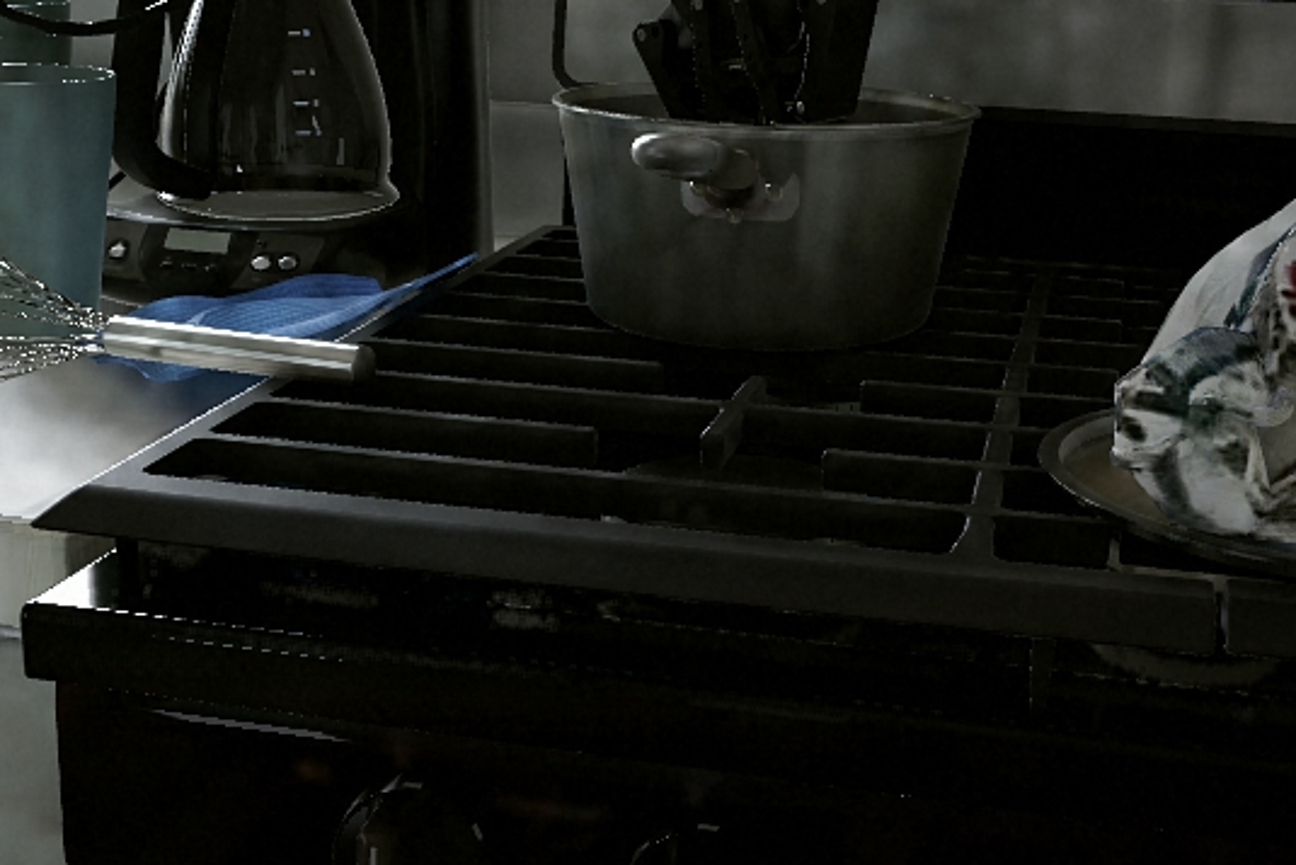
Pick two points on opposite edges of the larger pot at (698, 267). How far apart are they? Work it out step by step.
Actual span ≈ 16.5 cm
Edge pixels: (574, 213), (949, 222)
Apparent span = √((949 − 574)² + (222 − 213)²) = 375 px
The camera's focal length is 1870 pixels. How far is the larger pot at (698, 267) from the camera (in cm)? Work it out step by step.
Depth = focal length × actual span ÷ apparent span = 1870 × 16.5 ÷ 375 = 82.3 cm
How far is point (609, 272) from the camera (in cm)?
82.1
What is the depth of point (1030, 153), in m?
1.049
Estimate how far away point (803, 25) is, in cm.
80.0
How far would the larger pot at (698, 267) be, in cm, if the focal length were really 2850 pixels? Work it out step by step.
Depth = focal length × actual span ÷ apparent span = 2850 × 16.5 ÷ 375 = 125.4 cm
